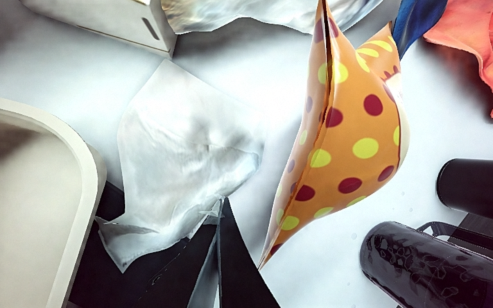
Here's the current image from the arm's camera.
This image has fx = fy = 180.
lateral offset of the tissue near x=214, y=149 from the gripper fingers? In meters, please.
0.012 meters to the left
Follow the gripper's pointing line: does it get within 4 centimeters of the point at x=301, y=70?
nope
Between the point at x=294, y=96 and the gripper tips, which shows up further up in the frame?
the point at x=294, y=96
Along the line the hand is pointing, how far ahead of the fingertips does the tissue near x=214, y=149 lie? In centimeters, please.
5.3 centimeters
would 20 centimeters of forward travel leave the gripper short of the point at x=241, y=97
nope
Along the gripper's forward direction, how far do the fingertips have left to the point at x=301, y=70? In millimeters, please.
116 millimeters
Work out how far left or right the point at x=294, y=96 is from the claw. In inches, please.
2.5 inches to the right
